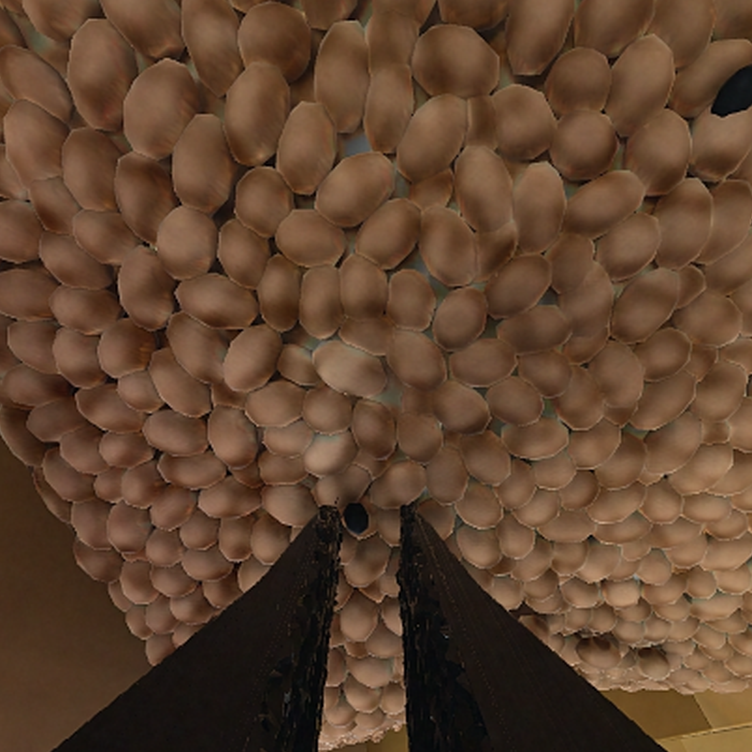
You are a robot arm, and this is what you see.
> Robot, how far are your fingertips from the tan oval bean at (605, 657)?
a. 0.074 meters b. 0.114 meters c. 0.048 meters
b
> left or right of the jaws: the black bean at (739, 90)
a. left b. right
b
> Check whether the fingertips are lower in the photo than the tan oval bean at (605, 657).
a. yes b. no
b
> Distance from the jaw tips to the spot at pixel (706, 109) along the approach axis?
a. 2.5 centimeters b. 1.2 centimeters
a
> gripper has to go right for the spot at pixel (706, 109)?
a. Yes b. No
a
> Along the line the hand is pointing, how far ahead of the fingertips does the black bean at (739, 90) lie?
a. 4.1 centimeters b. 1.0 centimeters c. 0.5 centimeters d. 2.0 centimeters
d
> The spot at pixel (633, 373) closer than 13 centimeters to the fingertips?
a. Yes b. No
a
